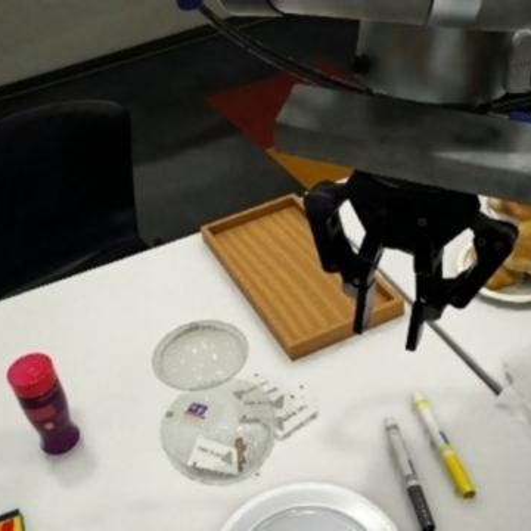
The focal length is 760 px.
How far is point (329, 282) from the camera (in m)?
1.023
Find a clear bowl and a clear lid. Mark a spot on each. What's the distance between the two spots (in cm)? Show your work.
Clear bowl: pixel (232, 419), depth ~ 85.1 cm
Clear lid: pixel (210, 341), depth ~ 92.6 cm
Difference across the image ~ 8.5 cm
Depth difference = 92.6 - 85.1 = 7.5 cm
Straight-line distance = sqrt(difference across the image**2 + depth difference**2) = sqrt(8.5**2 + 7.5**2) = 11.3 cm
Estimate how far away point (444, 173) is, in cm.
36.4
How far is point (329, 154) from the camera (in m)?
0.386
